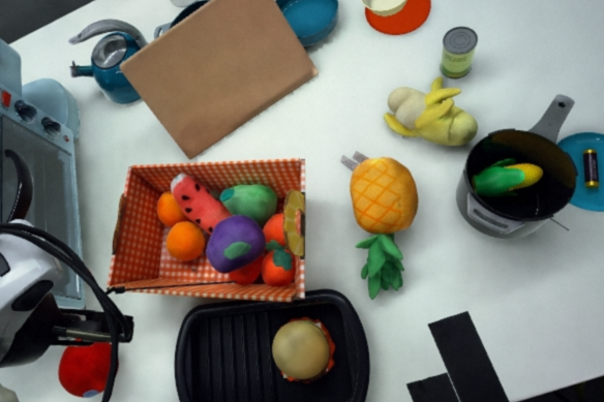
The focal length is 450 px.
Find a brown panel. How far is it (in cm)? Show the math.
Location: (258, 60)
Opposite edges: (152, 112), (287, 21)
Size in pixels = sqrt((287 - 152)**2 + (112 - 21)**2) = 163 px
Real size ~ 25.0 cm
Distance from the camera = focal length * real size / size in pixels = 450 * 25.0 / 163 = 69.0 cm
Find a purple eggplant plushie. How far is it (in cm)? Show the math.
Location: (246, 246)
Opposite edges: (206, 256), (261, 229)
Size in pixels = sqrt((261 - 206)**2 + (256 - 229)**2) = 61 px
Real size ~ 7.9 cm
Distance from the camera = focal length * real size / size in pixels = 450 * 7.9 / 61 = 58.3 cm
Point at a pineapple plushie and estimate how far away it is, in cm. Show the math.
Location: (371, 191)
Opposite edges: (375, 158), (398, 289)
Size in pixels = sqrt((398 - 375)**2 + (289 - 158)**2) = 133 px
Real size ~ 16.8 cm
Distance from the camera = focal length * real size / size in pixels = 450 * 16.8 / 133 = 56.8 cm
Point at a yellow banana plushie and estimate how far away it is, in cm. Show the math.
Location: (427, 111)
Opposite edges: (387, 98), (474, 118)
Size in pixels = sqrt((474 - 387)**2 + (118 - 98)**2) = 89 px
Real size ~ 11.5 cm
Distance from the camera = focal length * real size / size in pixels = 450 * 11.5 / 89 = 58.1 cm
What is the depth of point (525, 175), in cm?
54.5
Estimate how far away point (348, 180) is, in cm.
65.8
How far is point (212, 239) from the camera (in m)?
0.582
